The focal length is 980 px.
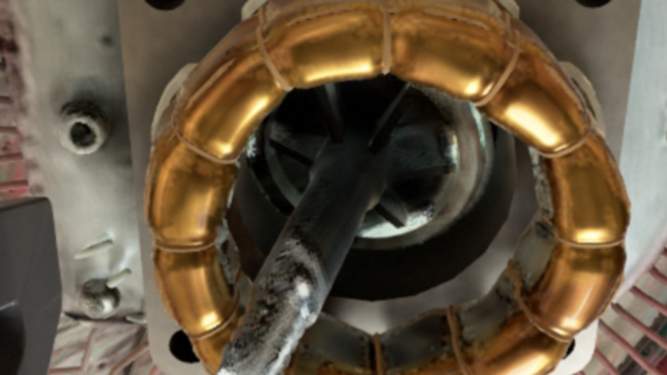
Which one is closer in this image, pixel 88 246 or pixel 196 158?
pixel 196 158

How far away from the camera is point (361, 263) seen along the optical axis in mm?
140

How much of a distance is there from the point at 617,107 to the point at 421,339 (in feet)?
0.123

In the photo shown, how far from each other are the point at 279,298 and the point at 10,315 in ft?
0.092

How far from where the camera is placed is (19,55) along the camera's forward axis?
13.6 centimetres

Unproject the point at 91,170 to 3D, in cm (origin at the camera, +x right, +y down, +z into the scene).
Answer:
(-3.6, -0.3, 14.4)

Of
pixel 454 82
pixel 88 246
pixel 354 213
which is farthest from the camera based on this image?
pixel 88 246

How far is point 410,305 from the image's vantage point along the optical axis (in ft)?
0.432

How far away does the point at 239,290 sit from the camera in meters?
0.120

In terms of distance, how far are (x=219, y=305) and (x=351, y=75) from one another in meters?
0.031

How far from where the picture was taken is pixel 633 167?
14.5 centimetres

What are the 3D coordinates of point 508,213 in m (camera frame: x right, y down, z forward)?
(0.022, 0.003, 0.126)

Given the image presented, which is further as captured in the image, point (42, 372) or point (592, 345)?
point (592, 345)

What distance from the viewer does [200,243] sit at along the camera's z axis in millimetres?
108

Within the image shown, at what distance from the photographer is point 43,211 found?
0.350 ft

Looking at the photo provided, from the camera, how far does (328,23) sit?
0.319 ft

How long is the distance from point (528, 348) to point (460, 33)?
39 mm
